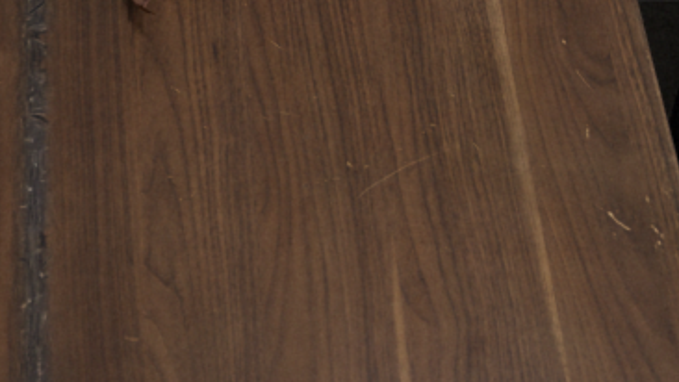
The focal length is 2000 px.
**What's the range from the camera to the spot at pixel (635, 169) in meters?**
Its depth is about 1.45 metres.

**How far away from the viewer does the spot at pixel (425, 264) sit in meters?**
It's roughly 1.39 metres from the lens.

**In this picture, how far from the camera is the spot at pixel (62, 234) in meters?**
I'd estimate 1.39 metres.

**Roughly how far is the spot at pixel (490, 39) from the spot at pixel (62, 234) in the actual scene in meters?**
approx 0.37 metres

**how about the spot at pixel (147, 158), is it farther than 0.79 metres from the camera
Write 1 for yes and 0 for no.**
1

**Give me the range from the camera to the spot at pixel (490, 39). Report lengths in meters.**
It's about 1.53 metres away.

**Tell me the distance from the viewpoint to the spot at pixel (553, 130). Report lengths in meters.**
About 1.47 metres from the camera.

